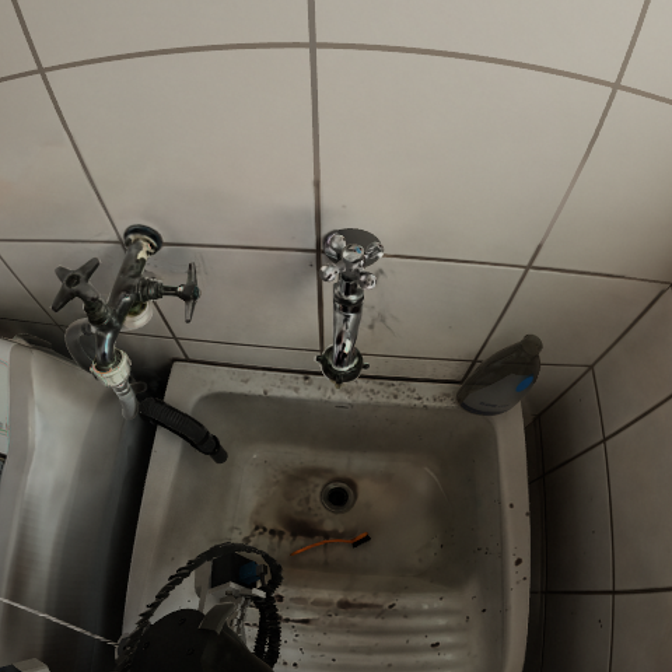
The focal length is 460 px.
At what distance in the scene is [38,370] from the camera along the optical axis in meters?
0.49

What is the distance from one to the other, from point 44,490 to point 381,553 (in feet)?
1.96

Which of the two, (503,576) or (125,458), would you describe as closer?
(503,576)

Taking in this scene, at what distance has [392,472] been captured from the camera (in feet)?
2.85

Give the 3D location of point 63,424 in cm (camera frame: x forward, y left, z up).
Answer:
(49.8, 34.1, -11.8)

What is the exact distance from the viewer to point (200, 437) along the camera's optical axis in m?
0.60

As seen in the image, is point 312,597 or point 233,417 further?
point 233,417

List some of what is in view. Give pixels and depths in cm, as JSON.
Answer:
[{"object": "chrome wall tap", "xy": [343, 370], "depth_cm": 35.6}, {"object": "chrome water valve", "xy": [105, 324], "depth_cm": 34.6}, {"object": "grey inlet hose", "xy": [109, 380], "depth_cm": 36.3}, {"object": "translucent grey bottle", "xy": [501, 374], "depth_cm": 51.2}, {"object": "black drain hose", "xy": [168, 416], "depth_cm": 57.7}]

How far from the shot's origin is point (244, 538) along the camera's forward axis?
79.9 cm

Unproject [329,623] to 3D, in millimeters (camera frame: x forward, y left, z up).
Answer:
(553, 4, -404)

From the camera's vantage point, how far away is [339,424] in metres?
0.72

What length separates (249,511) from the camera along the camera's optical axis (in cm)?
82.6

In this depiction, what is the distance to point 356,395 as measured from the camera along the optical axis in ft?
2.12

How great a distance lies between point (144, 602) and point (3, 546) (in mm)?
203

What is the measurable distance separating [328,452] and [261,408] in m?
0.22

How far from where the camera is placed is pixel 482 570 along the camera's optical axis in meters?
0.60

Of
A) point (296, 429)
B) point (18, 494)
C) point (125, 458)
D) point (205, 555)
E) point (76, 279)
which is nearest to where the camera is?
point (205, 555)

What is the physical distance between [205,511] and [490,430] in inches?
18.12
